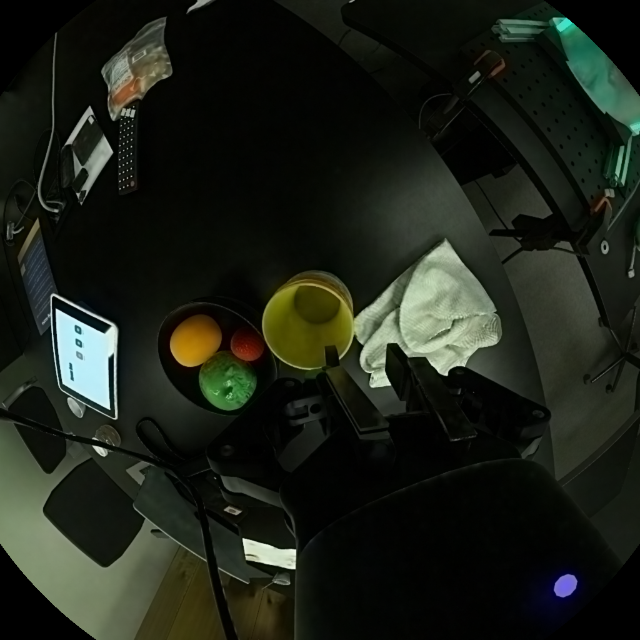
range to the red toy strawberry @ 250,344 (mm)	320
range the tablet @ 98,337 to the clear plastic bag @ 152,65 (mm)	496
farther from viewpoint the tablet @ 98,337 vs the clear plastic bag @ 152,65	tablet
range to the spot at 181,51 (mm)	253
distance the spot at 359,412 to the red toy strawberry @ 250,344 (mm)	257
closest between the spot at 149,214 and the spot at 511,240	spot at 149,214
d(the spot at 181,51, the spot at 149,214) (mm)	314
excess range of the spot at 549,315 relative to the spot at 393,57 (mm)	253
